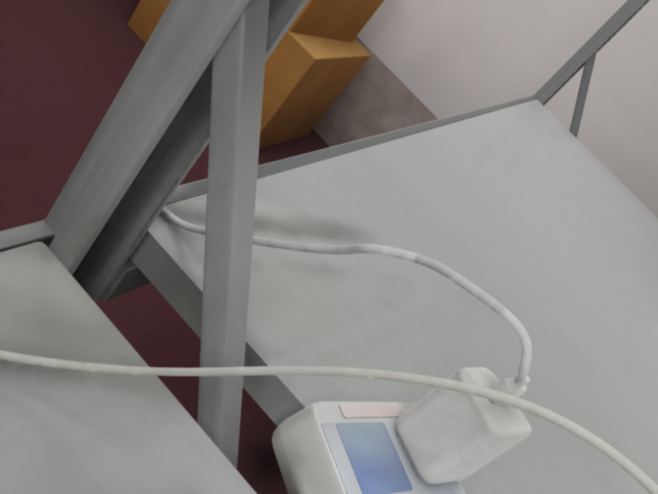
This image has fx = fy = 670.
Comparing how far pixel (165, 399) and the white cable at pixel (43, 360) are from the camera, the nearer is the white cable at pixel (43, 360).
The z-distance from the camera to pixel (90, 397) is 26.9 cm.
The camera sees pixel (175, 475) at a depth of 27.0 cm.
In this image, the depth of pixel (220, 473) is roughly 28.3 cm.
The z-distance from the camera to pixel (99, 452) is 25.6 cm.
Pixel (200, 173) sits 178.7 cm from the camera.
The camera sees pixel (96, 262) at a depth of 37.3 cm.
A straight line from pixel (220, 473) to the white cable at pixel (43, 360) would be 8.8 cm long.
